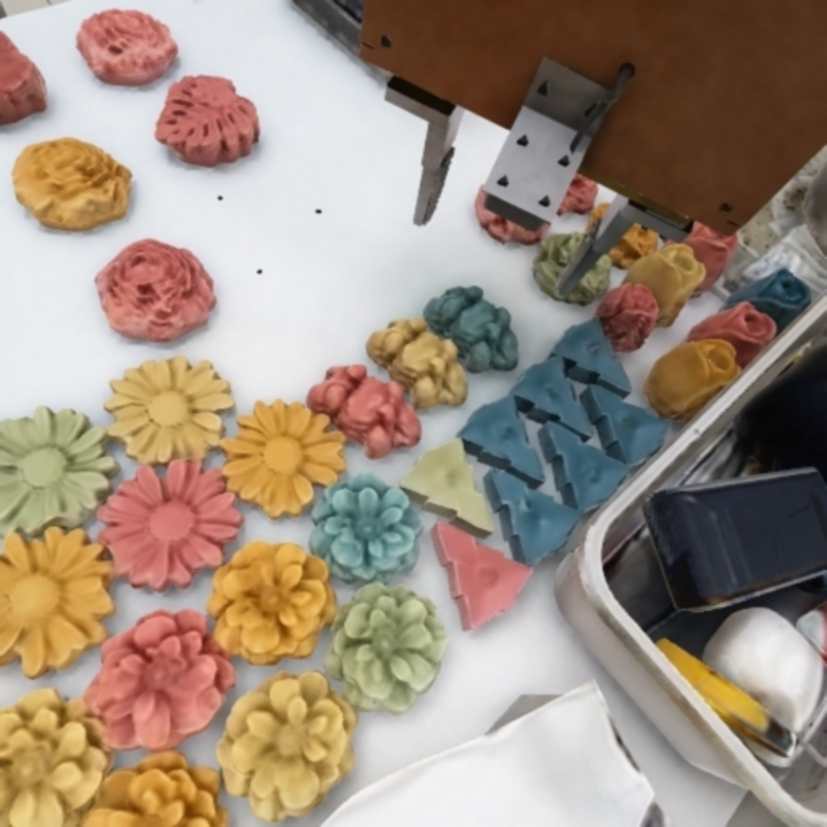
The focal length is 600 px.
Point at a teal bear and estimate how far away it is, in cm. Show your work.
Position in the image: (486, 340)
Opposite edges: (445, 292), (512, 369)
Size in the image = √((512 − 445)² + (369 − 292)²) = 102 px
True size ≈ 5.8 cm
Depth = focal length × true size / size in the image = 600 × 5.8 / 102 = 34.1 cm
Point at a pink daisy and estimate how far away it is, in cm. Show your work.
Position in the image: (152, 540)
Opposite edges: (135, 475), (198, 569)
Size in the image = √((198 − 135)² + (569 − 475)²) = 113 px
True size ≈ 5.0 cm
Depth = focal length × true size / size in the image = 600 × 5.0 / 113 = 26.5 cm
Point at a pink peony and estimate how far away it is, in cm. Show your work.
Position in the image: (115, 44)
Opposite edges: (124, 85), (130, 9)
Size in the image = √((130 − 124)² + (85 − 9)²) = 76 px
True size ≈ 4.5 cm
Depth = focal length × true size / size in the image = 600 × 4.5 / 76 = 35.5 cm
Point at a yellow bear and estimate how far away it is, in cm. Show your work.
Position in the image: (428, 365)
Opposite edges: (389, 324), (459, 405)
Size in the image = √((459 − 389)² + (405 − 324)²) = 107 px
True size ≈ 5.7 cm
Depth = focal length × true size / size in the image = 600 × 5.7 / 107 = 32.0 cm
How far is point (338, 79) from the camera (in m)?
0.408
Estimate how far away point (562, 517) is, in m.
0.286
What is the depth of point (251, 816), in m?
0.226
